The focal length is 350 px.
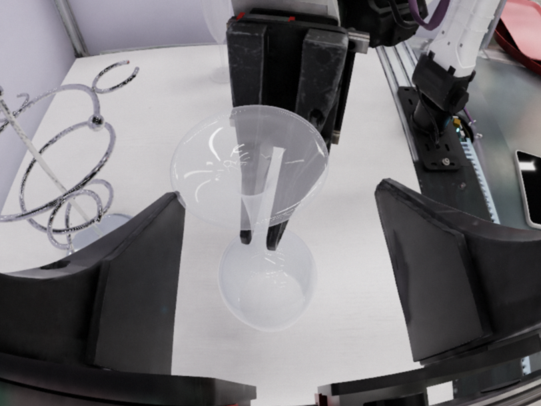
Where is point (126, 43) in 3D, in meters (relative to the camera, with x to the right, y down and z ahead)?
(-0.362, -0.398, 0.759)

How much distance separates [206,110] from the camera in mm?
597

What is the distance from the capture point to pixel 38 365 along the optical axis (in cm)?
2.8

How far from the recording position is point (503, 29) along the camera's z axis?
2.621ft

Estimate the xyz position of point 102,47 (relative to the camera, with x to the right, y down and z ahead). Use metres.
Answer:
(-0.430, -0.397, 0.761)

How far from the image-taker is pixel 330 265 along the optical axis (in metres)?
0.450

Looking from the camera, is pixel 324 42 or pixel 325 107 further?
pixel 325 107

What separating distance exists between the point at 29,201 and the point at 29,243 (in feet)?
0.280

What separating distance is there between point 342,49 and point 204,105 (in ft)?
1.596

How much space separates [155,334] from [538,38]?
3.662ft

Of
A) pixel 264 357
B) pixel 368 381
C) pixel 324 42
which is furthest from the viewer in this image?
pixel 264 357

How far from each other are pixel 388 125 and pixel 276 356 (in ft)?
1.384

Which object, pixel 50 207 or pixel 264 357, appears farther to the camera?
pixel 264 357

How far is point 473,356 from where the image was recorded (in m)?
0.070

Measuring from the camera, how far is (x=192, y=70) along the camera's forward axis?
65.9 cm

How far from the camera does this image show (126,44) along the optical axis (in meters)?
0.761

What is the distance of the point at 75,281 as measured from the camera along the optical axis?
0.068 m
